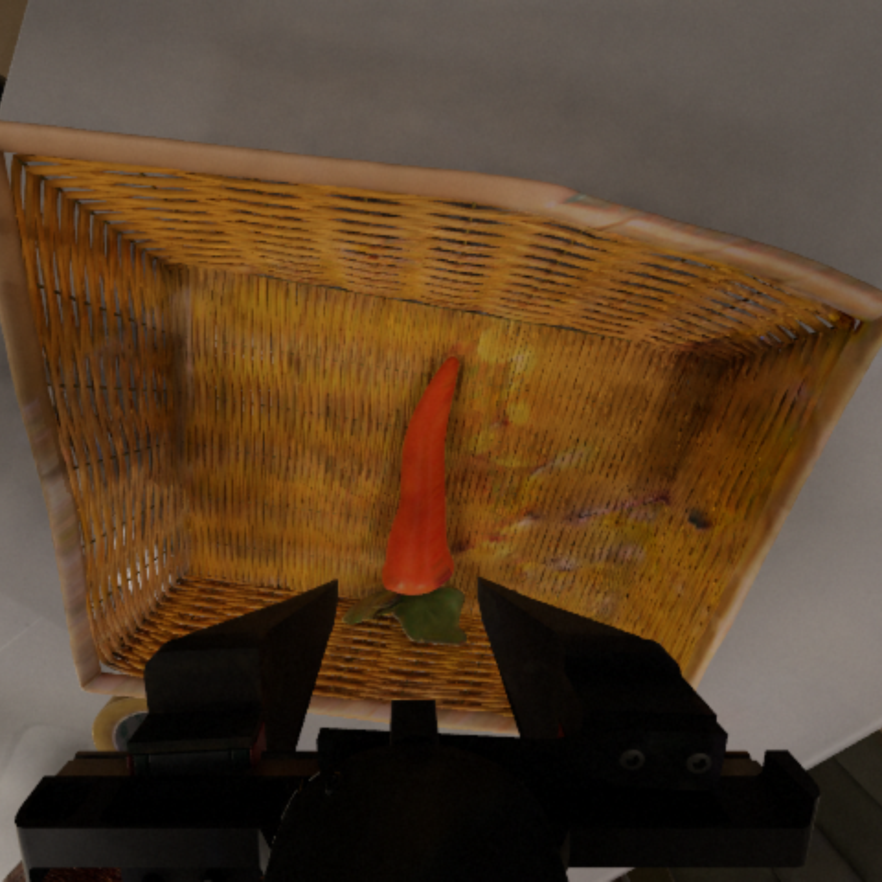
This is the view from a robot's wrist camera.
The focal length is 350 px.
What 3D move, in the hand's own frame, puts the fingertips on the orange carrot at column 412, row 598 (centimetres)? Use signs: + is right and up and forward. [0.4, -5.2, 6.9]
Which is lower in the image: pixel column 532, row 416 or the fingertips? The fingertips
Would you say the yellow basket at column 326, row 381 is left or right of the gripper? left
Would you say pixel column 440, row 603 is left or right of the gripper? right
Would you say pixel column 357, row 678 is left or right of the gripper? left
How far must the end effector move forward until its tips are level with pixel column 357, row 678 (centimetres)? 6.1
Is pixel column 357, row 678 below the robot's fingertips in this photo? Yes
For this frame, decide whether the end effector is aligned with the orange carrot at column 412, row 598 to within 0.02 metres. No
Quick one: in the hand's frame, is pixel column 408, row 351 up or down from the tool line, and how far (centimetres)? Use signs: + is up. 11.7
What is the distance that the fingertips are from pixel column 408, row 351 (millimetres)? 134
